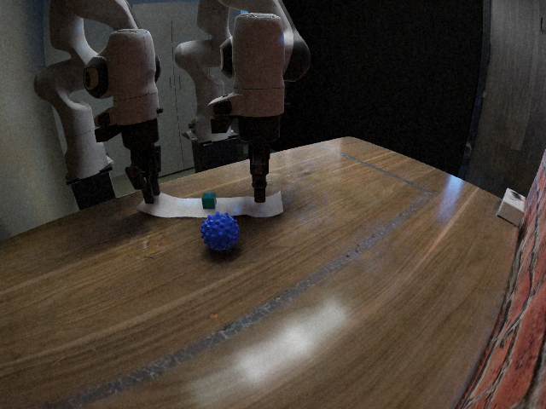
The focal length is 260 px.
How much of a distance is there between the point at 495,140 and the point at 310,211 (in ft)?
5.704

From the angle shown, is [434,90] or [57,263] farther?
[434,90]

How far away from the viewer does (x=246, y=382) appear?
9.18 inches

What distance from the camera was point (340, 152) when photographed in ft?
2.778

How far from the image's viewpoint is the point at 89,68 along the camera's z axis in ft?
1.161

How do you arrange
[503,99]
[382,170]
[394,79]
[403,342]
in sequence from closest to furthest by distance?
[403,342], [382,170], [503,99], [394,79]

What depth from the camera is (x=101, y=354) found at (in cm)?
23.6

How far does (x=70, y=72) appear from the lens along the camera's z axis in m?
0.529

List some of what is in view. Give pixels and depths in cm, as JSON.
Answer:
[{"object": "blue spiky ball", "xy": [217, 225], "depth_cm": 38.8}, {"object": "white box", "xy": [515, 200], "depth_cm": 48.5}]

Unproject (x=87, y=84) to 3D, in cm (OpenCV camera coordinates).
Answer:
(-36.3, -23.4, 37.8)

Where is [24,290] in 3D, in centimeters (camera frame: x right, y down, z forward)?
(-44.5, 15.3, 29.3)

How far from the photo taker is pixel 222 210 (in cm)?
52.5

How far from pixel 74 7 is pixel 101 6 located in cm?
6.5

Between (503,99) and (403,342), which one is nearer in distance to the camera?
(403,342)

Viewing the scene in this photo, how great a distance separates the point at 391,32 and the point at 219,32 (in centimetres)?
164.3

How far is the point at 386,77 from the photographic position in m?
1.823

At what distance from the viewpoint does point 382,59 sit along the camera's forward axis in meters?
1.774

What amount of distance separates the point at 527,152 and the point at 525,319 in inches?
70.90
